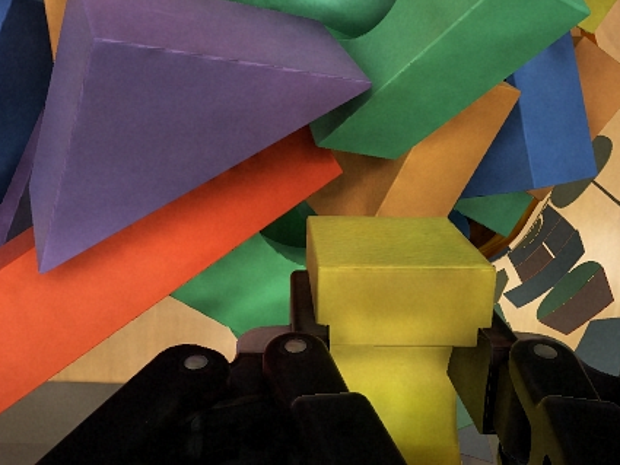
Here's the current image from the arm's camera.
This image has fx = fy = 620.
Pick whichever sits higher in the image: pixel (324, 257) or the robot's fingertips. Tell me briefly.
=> In the image, pixel (324, 257) appears higher than the robot's fingertips.
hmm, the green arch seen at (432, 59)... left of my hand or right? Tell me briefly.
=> Looks like right.
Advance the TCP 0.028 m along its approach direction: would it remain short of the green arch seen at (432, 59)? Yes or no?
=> no
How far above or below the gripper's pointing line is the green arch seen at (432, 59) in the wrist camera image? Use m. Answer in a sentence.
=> I'd say 0.063 m up.
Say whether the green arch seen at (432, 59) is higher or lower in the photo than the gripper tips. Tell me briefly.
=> The green arch seen at (432, 59) is higher in the photo.
